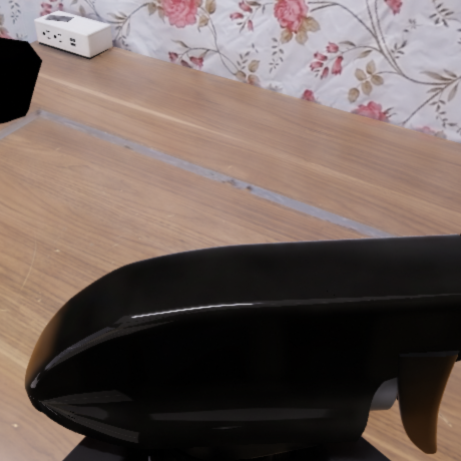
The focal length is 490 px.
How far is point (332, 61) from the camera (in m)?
0.788
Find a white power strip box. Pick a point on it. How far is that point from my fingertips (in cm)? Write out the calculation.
Where the fingertips would meet: at (209, 405), depth ~ 11.9 cm
White power strip box: at (57, 33), depth ~ 94.8 cm
Forward = object depth - fingertip depth = 94.8 - 11.9 = 82.9 cm
Right of the fingertips ~ -26.2 cm
Down from the fingertips ~ -44.0 cm
Distance = sqrt(forward**2 + right**2 + down**2) = sqrt(82.9**2 + (-26.2)**2 + (-44.0)**2) = 97.4 cm
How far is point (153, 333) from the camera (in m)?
0.074
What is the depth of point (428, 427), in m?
0.098
